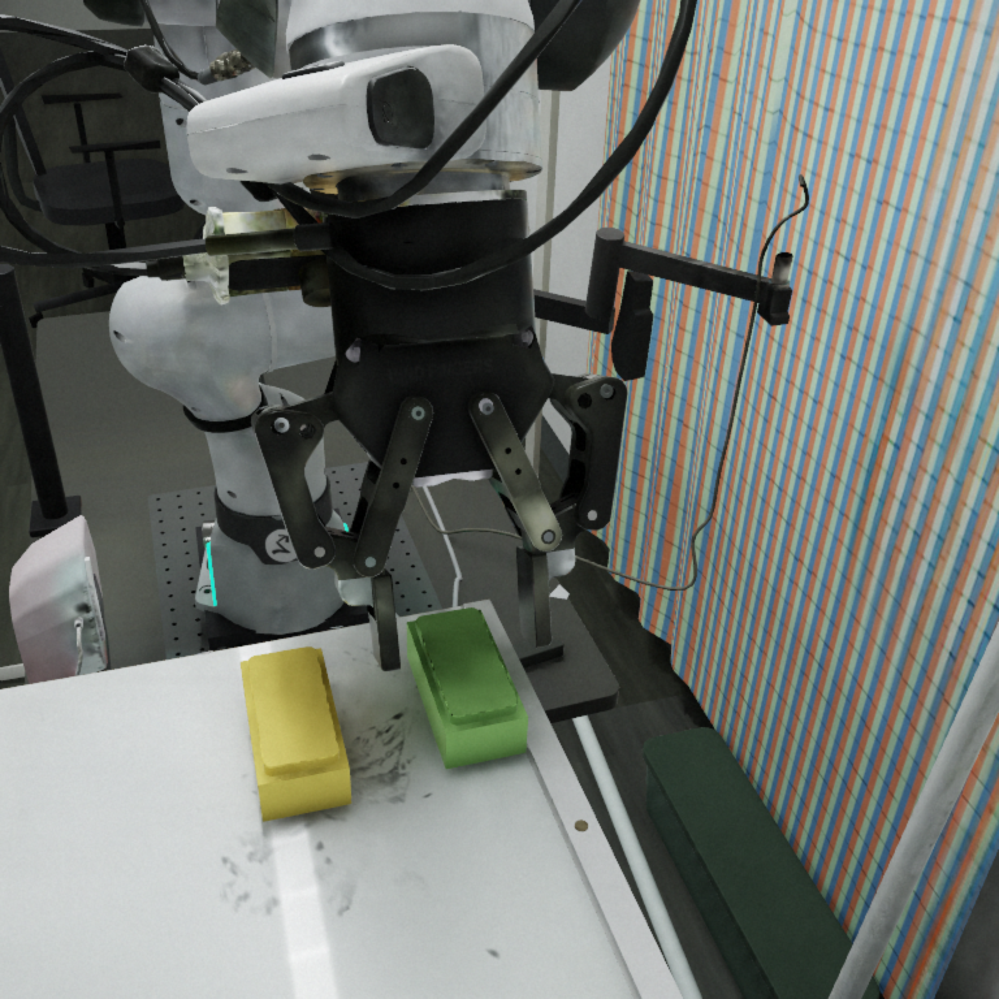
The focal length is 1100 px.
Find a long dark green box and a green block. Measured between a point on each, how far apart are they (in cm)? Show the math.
Long dark green box: at (761, 937), depth: about 177.0 cm
Green block: at (468, 695), depth: about 41.3 cm
Gap across the image: about 76.5 cm
Depth gap = 177.0 - 41.3 = 135.7 cm
Distance = sqrt(gap across the image^2 + depth gap^2) = sqrt(76.5^2 + 135.7^2) = 155.8 cm
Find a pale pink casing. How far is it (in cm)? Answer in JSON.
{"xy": [61, 612], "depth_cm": 99.5}
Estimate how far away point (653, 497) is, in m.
2.269
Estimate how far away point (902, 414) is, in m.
1.466
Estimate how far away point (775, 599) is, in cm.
186.6
